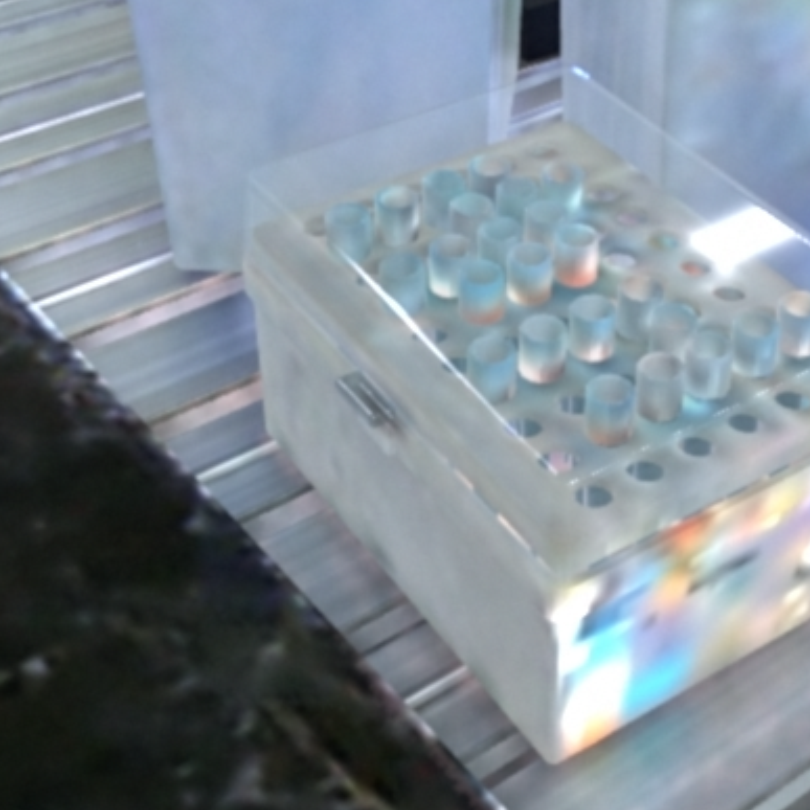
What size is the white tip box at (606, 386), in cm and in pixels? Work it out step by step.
Real size ≈ 13.3 cm
Endpoints: (383, 123), (804, 621)
Size in the image = √((804 - 383)² + (621 - 123)²) = 652 px
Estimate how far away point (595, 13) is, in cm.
40.3
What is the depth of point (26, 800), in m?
0.299
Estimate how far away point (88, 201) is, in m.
0.455
